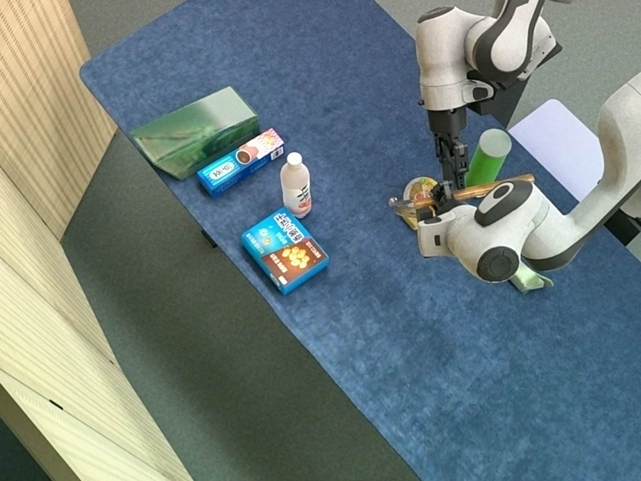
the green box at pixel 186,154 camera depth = 1.86 m
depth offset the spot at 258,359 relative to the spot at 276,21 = 0.41 m
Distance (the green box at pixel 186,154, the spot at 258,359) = 0.87 m
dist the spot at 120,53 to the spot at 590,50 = 1.80 m
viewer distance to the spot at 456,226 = 1.37 m
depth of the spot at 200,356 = 2.49 m
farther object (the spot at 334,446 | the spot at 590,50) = the spot at 590,50
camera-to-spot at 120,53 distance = 2.04 m
